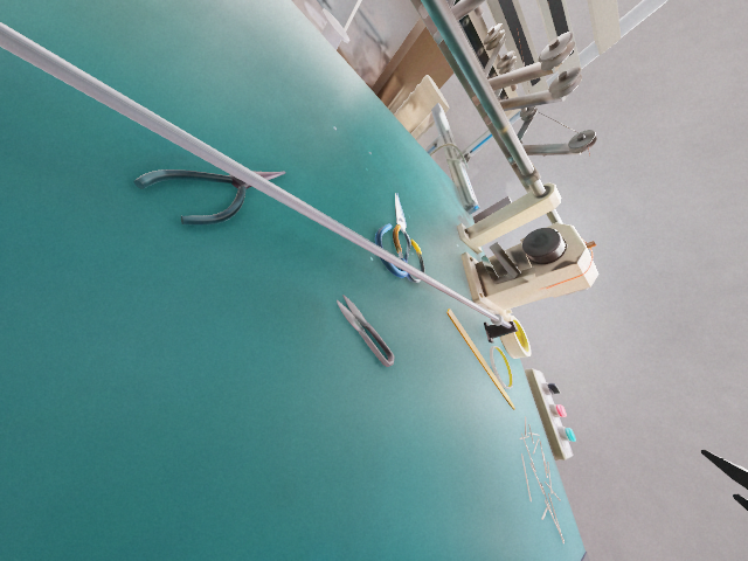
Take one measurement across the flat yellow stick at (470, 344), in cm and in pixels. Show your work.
True span ~ 23.1 cm
Edges: (447, 309), (514, 410)
Span in the image = sqrt((514 - 447)**2 + (410 - 309)**2) = 121 px
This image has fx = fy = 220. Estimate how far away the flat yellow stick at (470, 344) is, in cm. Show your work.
Depth = focal length * true span / span in the image = 220 * 23.1 / 121 = 42.0 cm
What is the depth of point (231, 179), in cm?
19.7
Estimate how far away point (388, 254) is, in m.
0.241
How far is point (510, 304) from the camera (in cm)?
53.6
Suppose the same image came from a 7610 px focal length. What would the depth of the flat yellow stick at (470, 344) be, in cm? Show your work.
Depth = focal length * true span / span in the image = 7610 * 23.1 / 121 = 1452.8 cm
